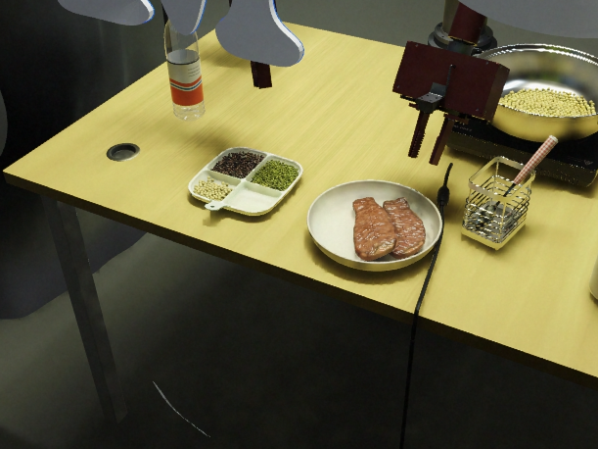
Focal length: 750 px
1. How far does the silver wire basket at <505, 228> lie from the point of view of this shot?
3.9 ft
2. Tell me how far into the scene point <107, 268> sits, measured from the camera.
7.4 ft
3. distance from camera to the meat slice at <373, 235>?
3.8 ft
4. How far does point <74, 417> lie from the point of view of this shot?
6.0 ft
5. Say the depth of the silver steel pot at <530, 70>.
4.7 ft
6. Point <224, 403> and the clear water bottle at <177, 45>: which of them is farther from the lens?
Point <224, 403>
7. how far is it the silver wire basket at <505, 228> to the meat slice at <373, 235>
0.7 ft
